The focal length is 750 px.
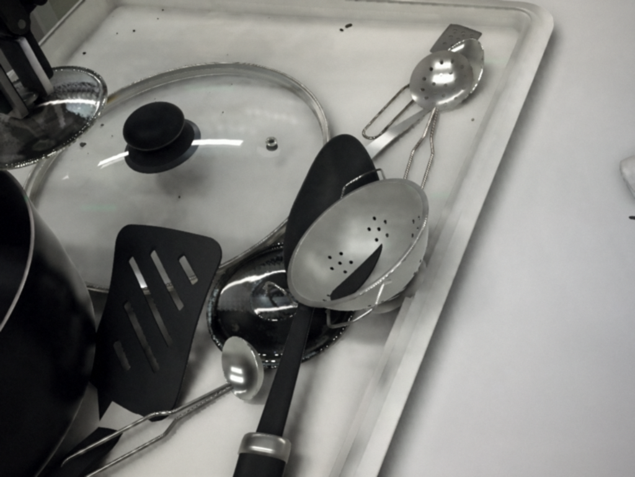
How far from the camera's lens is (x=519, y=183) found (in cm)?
51.0

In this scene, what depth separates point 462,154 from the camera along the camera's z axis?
1.748 ft

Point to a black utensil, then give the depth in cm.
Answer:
(254,452), 38.3 cm

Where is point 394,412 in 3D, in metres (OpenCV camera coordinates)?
(0.041, 0.092, 0.396)

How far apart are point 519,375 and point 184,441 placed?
7.59 inches

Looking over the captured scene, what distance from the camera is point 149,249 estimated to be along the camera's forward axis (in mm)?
471

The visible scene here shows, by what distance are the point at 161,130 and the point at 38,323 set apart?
0.608 ft

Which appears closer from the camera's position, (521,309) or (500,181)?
(521,309)

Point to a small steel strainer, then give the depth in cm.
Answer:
(373, 199), 47.4 cm

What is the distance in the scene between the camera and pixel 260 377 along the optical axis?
420mm

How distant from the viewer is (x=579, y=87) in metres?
0.562

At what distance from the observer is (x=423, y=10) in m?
0.636

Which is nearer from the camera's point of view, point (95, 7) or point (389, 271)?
point (389, 271)

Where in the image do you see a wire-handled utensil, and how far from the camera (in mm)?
[432,75], 580 mm

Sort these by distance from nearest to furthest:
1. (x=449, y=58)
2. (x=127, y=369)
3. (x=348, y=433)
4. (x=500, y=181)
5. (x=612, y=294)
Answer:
1. (x=348, y=433)
2. (x=612, y=294)
3. (x=127, y=369)
4. (x=500, y=181)
5. (x=449, y=58)

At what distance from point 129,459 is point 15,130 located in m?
0.196

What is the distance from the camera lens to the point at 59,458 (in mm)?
436

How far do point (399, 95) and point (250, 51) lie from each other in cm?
15.9

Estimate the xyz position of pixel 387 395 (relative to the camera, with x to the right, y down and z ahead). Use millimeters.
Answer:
(38, 85, 403)

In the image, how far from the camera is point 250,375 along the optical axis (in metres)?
0.442
